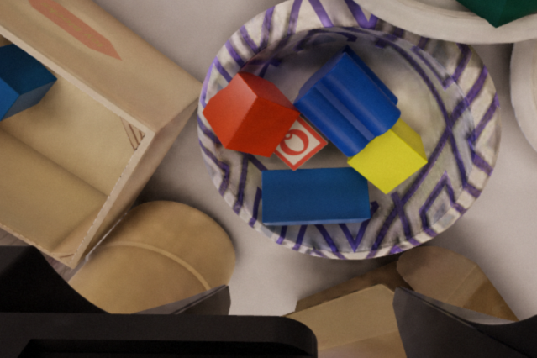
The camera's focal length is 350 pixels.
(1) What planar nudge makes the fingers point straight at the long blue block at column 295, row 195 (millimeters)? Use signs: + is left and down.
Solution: (9, -16)
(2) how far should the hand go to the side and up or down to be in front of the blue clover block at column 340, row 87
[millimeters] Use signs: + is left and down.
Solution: (-13, -78)
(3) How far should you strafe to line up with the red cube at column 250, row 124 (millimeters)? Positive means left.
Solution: 28
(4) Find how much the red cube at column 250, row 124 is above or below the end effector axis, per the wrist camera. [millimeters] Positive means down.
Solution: -64
